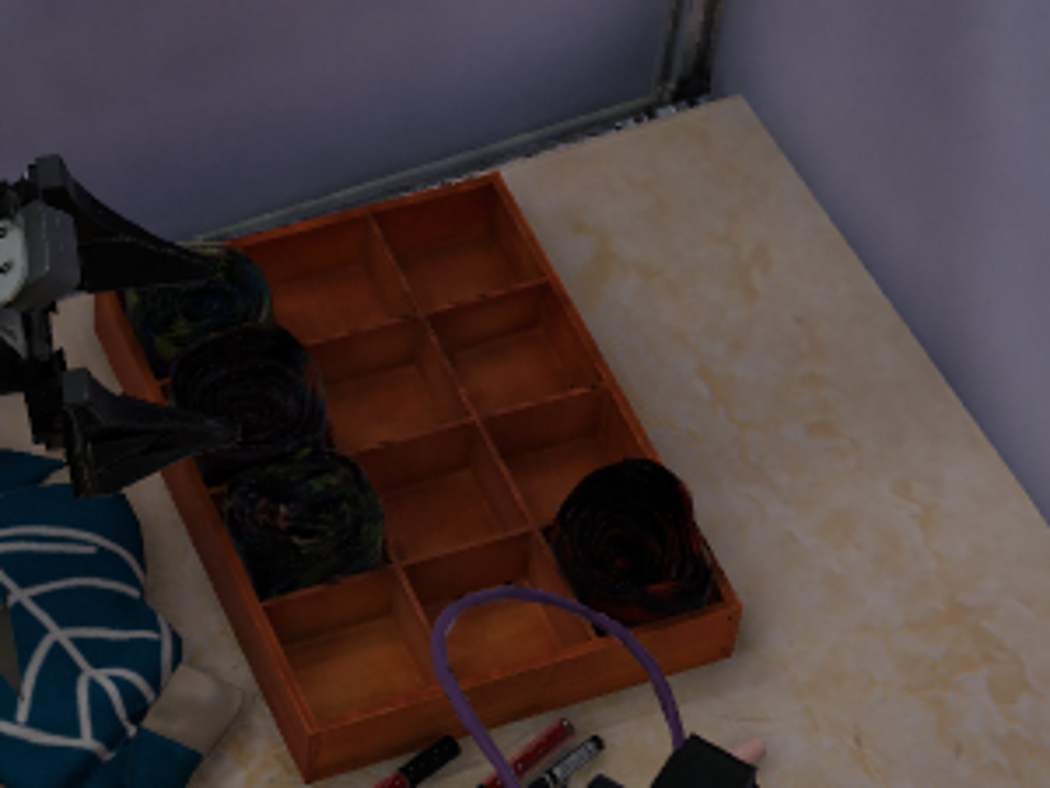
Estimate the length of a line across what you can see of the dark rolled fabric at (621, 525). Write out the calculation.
Real span ≈ 9.7 cm
Opposite edges: (603, 466), (652, 622)
Span in the image = √((652 - 603)² + (622 - 466)²) = 164 px
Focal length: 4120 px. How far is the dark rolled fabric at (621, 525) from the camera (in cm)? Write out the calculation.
Depth = focal length × real span / span in the image = 4120 × 9.7 / 164 = 243.7 cm
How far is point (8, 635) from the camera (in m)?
2.330
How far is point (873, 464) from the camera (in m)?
2.453
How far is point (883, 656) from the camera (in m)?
2.362
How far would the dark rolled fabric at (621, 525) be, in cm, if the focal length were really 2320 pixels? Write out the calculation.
Depth = focal length × real span / span in the image = 2320 × 9.7 / 164 = 137.2 cm
